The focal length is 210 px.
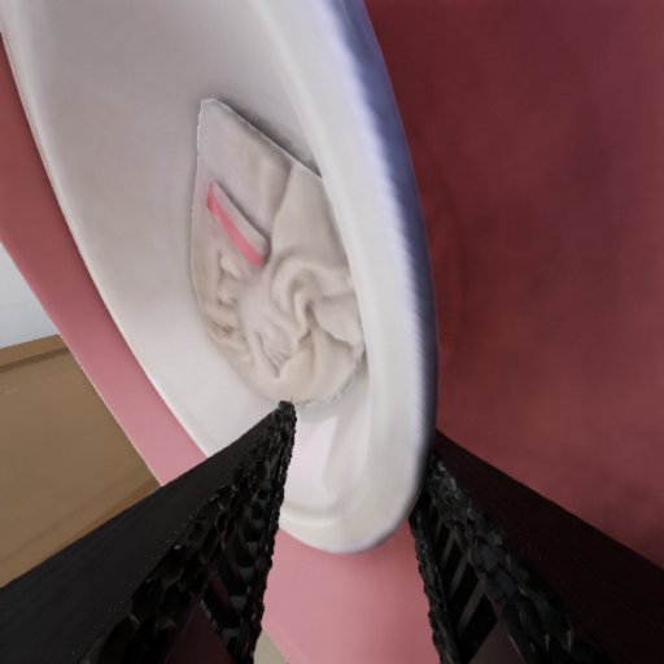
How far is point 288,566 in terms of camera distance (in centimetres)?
18.5

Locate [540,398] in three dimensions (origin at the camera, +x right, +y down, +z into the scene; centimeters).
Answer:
(6.8, 2.2, 6.9)

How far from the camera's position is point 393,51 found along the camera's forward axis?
8.9 cm

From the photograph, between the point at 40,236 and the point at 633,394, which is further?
the point at 40,236

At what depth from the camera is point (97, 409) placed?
97.4 cm

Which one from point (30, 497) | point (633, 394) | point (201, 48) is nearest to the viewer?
point (633, 394)

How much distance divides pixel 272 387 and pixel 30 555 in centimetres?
148.5

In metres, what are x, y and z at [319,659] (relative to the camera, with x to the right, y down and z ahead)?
(-0.008, 0.205, 0.132)

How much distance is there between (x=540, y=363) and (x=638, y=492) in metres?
0.034

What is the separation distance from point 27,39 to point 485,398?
0.316 meters

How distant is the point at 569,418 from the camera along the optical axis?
0.058 m

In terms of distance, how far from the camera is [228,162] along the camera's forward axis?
0.514 ft

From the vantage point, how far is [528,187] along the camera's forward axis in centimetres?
6.1

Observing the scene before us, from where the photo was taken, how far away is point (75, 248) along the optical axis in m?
0.237

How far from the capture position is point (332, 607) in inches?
5.73

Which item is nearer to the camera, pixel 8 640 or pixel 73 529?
pixel 8 640

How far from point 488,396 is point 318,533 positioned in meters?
0.123
